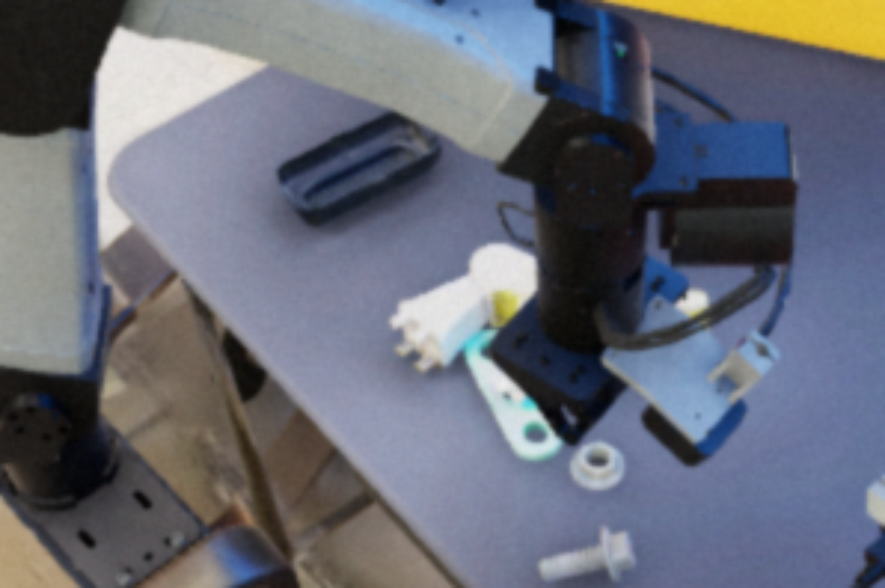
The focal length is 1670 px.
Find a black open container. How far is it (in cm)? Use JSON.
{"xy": [363, 161], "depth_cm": 116.0}
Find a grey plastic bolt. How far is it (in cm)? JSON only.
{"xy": [574, 562], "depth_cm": 97.5}
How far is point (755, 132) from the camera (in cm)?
80.4
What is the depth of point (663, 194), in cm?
78.7
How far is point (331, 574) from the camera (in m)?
1.79
